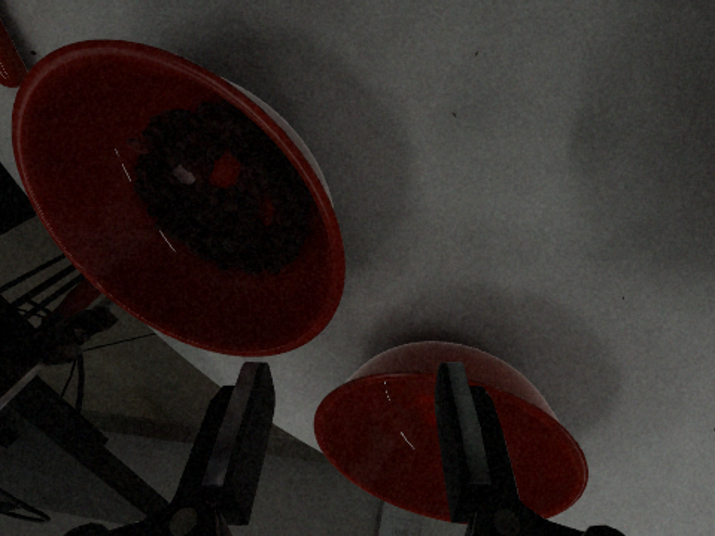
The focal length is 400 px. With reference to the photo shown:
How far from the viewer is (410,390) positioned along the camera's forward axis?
0.294 metres

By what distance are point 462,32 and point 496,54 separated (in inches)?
0.64

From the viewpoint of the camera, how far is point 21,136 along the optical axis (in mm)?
178

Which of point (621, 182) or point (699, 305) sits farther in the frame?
point (699, 305)

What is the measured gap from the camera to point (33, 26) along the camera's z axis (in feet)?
0.681

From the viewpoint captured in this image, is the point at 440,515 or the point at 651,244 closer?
the point at 651,244

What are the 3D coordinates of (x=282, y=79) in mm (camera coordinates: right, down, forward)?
(-35, -88, 189)

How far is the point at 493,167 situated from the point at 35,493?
0.555 metres

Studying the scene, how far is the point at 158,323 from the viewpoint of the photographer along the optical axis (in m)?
0.239

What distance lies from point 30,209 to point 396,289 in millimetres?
357

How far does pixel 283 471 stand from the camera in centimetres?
181.6

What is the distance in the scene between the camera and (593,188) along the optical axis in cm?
17.9

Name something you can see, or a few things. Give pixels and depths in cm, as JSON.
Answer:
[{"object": "red bowl", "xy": [90, 203], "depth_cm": 22.1}]

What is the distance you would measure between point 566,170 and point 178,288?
225 millimetres

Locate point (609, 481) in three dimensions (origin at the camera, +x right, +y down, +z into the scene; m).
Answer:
(0.194, 0.164, 0.303)

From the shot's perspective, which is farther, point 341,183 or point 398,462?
point 398,462

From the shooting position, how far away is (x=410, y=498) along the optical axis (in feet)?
0.973

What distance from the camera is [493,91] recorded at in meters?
0.167
